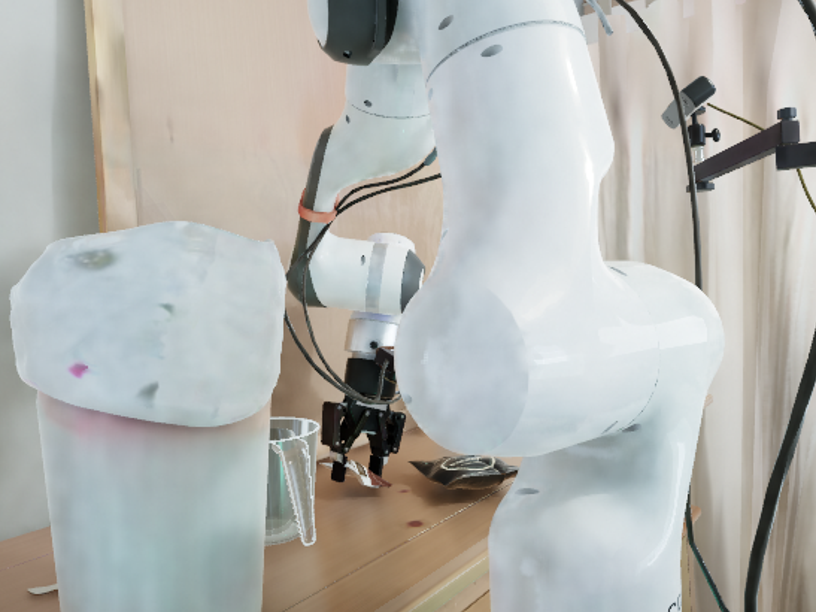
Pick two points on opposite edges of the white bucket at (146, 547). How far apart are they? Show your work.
Physical size ~ 16.4 cm
Opposite edges: (52, 537), (263, 543)
Size in pixels = sqrt((263 - 52)**2 + (543 - 537)**2) = 211 px
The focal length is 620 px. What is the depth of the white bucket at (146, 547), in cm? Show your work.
Distance = focal length * physical size / size in pixels = 620 * 16.4 / 211 = 48.2 cm
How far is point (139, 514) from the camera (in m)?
0.452
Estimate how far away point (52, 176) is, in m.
0.852
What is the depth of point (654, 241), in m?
2.153
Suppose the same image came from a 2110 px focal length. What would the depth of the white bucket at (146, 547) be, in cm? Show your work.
Distance = focal length * physical size / size in pixels = 2110 * 16.4 / 211 = 164.0 cm
